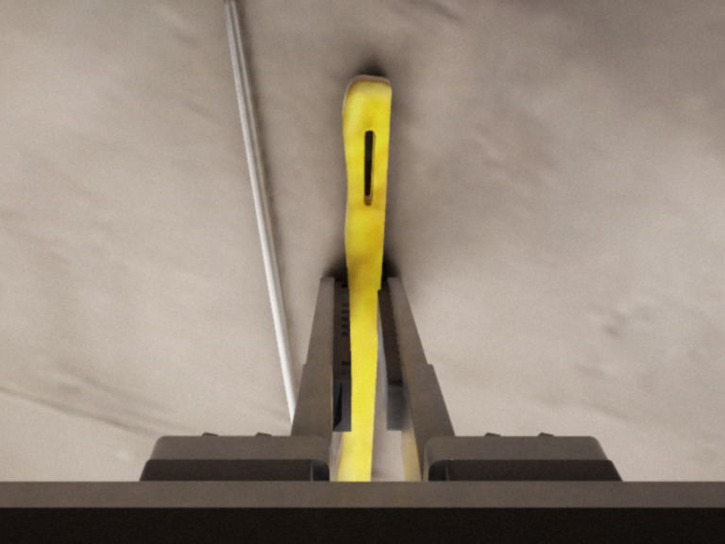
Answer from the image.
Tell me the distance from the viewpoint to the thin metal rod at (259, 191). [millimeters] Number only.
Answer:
200
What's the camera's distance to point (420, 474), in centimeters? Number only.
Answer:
12.6
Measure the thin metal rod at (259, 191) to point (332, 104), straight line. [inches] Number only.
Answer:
1.1
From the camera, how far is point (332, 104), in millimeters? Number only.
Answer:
196
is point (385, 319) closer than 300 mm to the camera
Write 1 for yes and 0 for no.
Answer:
1
